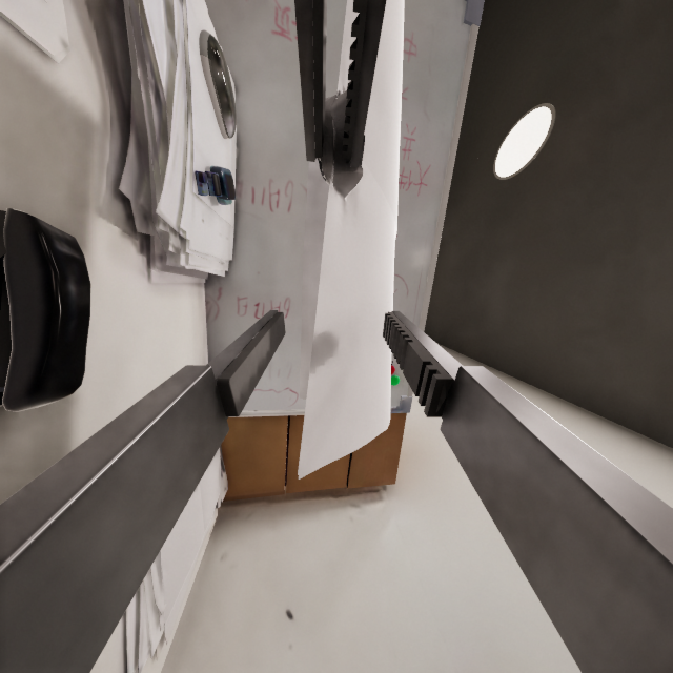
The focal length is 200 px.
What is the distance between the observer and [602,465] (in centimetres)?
2.4

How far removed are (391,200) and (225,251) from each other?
0.342 m

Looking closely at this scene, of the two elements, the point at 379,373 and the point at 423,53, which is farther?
the point at 423,53

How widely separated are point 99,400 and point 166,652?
1.588 ft

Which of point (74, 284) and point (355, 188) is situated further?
point (74, 284)

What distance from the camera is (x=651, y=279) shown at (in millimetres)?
1079

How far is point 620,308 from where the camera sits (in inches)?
46.34

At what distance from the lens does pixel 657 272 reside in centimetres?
106.1

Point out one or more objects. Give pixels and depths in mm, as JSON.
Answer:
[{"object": "smartwatch", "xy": [224, 181], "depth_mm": 277}, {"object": "dark grey computer mouse", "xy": [221, 77], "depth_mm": 256}]

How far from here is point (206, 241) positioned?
0.971 feet

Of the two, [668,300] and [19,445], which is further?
[668,300]

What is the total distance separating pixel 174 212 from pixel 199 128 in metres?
0.119

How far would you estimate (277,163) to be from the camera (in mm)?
386

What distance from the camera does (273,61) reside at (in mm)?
353

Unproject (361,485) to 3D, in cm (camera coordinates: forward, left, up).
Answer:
(63.6, -7.9, -47.4)

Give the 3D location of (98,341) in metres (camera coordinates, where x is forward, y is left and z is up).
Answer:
(0.194, 0.231, -0.005)

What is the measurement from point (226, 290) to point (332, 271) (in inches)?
16.14

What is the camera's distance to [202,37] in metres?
0.234
